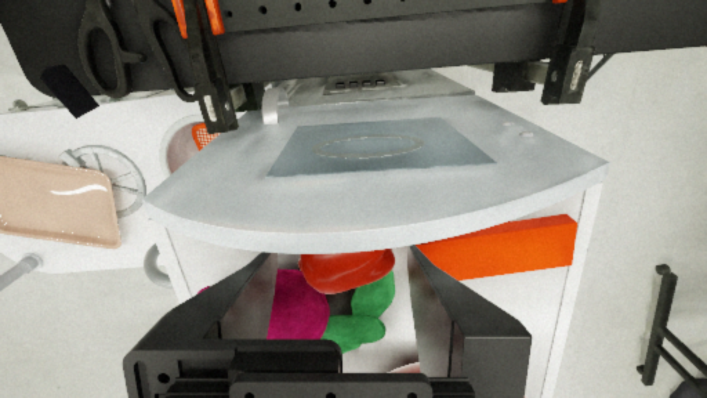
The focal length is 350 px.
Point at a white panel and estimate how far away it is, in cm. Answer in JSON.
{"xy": [298, 155], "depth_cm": 23.0}
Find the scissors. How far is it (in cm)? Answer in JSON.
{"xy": [105, 21], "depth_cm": 26.3}
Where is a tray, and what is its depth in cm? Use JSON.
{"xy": [57, 190], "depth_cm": 58.0}
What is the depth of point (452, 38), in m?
0.278
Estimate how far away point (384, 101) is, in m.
0.381
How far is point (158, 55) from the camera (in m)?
0.274
